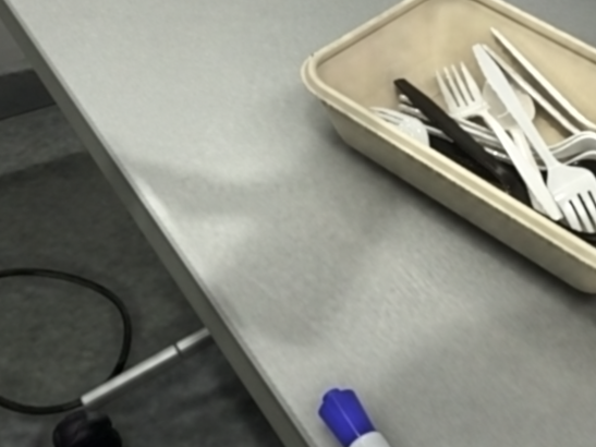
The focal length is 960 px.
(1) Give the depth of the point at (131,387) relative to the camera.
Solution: The point at (131,387) is at a depth of 119.5 centimetres.
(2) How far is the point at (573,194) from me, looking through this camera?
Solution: The distance between the lens and the point at (573,194) is 50.3 centimetres.
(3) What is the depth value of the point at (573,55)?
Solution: The distance from the camera to the point at (573,55) is 56.6 centimetres.
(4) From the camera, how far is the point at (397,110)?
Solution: From the viewpoint of this photo, the point at (397,110) is 58.0 centimetres away.
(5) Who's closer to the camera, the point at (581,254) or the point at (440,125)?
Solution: Weighing the point at (581,254) against the point at (440,125) for camera distance, the nearer is the point at (581,254).
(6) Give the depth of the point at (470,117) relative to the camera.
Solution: Measured from the camera, the point at (470,117) is 57.0 centimetres away.
